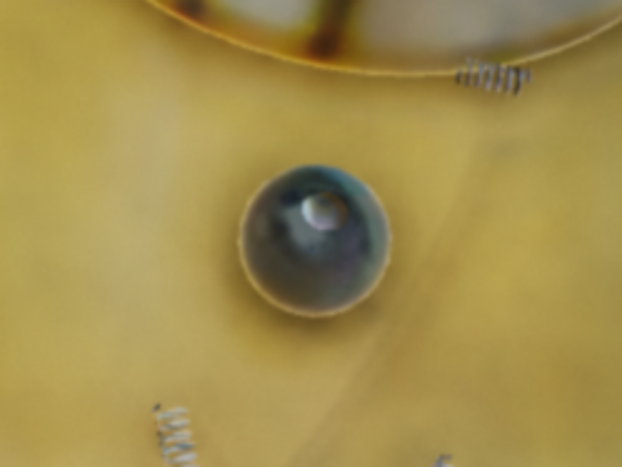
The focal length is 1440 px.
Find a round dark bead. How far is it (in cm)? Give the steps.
Position in the image: (340, 245)
Endpoints: (261, 187), (368, 294)
Apparent span = √((368 - 261)² + (294 - 187)²) = 151 px
Real span ≈ 1.8 cm
Depth = focal length · real span / apparent span = 1440 · 1.8 / 151 = 17.2 cm
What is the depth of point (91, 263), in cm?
17.9
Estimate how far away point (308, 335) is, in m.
0.177
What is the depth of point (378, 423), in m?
0.172
